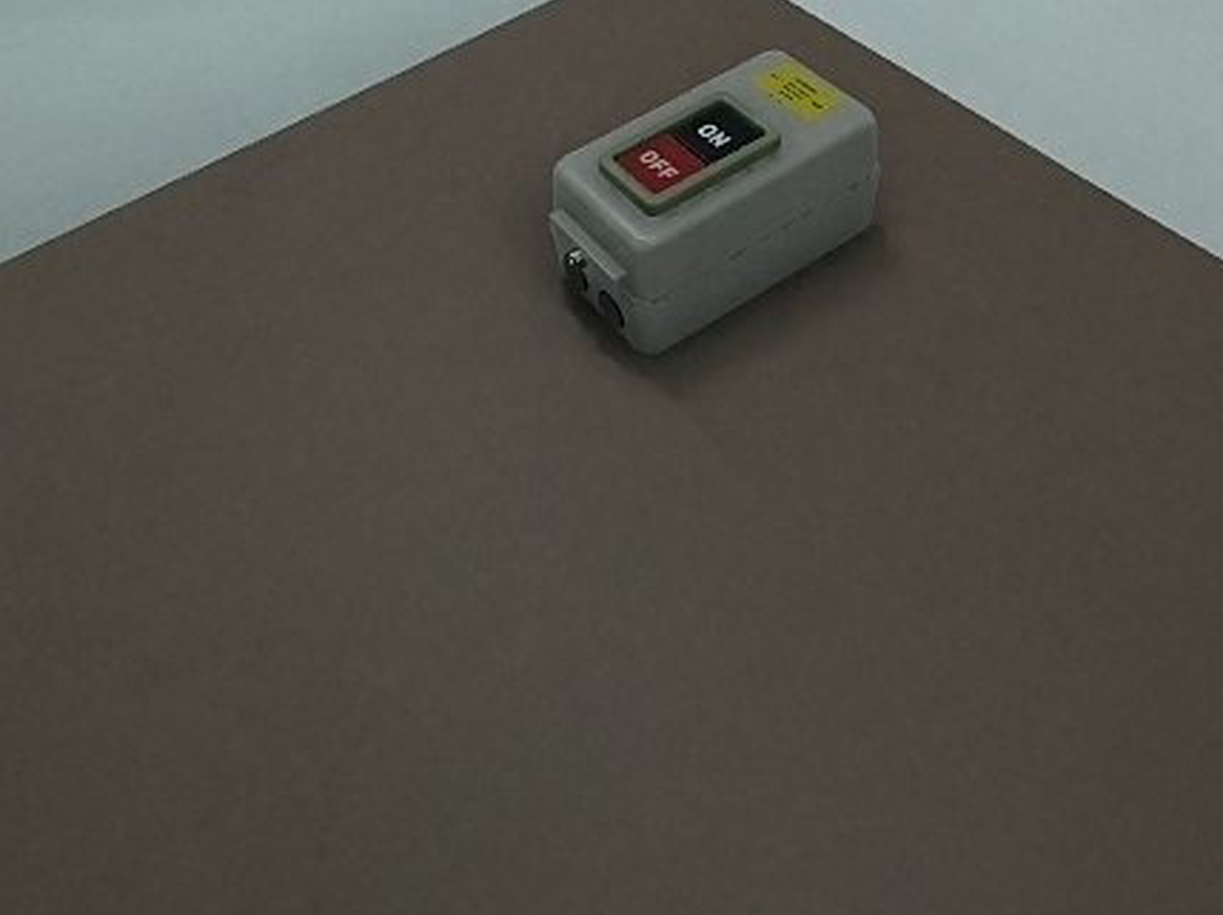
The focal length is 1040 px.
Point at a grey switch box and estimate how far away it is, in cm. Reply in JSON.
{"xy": [682, 240], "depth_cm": 32.4}
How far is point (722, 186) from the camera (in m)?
0.33
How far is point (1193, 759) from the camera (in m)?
0.26
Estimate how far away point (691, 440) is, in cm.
33.1
